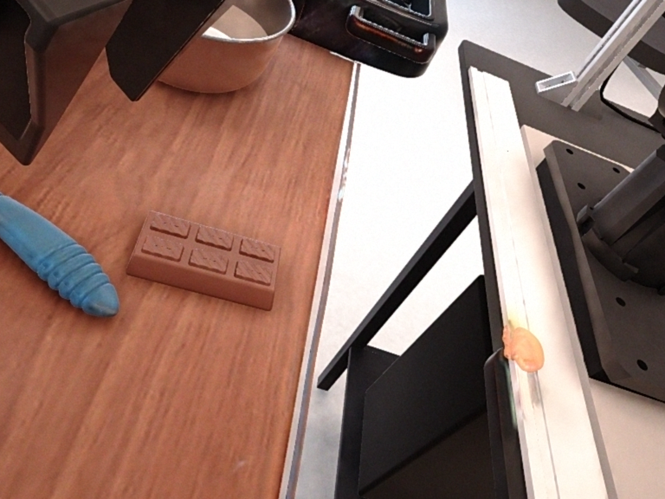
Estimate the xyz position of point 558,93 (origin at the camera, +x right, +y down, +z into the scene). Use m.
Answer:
(0.219, -0.152, 0.520)

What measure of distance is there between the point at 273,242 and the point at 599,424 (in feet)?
0.61

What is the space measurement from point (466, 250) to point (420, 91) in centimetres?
79.4

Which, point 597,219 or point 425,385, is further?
point 425,385

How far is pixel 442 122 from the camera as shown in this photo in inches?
75.27

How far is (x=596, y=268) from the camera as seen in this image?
0.31m

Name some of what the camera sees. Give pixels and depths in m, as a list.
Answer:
- chocolate [226,273]: 0.227 m
- blue handled utensil [86,282]: 0.197 m

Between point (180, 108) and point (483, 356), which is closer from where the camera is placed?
point (180, 108)

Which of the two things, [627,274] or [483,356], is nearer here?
[627,274]

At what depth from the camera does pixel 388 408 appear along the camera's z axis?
75.1 centimetres

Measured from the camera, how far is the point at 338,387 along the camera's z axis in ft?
3.48

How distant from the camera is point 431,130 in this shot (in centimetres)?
185.0

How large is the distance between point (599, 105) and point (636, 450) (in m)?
0.37

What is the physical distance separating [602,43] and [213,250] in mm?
443

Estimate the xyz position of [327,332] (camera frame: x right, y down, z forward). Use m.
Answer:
(-0.012, 0.181, 1.138)

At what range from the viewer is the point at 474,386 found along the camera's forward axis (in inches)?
21.98

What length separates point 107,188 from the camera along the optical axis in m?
0.25

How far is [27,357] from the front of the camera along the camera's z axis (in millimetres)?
185
